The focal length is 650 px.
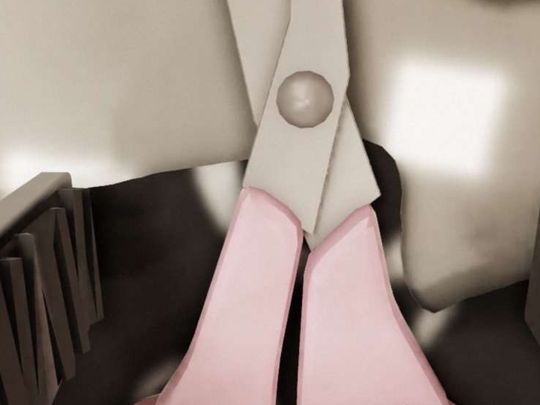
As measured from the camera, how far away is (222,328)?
89mm

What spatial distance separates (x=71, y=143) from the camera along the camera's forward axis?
0.318ft

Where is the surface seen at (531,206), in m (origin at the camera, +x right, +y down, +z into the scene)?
(0.038, 0.001, 0.095)

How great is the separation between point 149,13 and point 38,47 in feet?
0.056

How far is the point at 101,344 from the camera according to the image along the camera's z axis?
0.327 ft

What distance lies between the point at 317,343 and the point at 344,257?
0.013m

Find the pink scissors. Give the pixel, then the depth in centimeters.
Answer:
(298, 35), 7.7 centimeters

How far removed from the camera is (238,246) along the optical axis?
85 millimetres

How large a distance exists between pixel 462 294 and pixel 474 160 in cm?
2.1

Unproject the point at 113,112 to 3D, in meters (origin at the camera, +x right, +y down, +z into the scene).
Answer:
(-0.023, -0.013, 0.095)

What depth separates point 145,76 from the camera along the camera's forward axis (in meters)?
0.093

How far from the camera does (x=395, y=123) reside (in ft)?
0.305

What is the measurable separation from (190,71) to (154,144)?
0.012 meters

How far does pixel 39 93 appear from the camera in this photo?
9.5 centimetres

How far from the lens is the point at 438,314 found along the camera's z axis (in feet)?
0.312
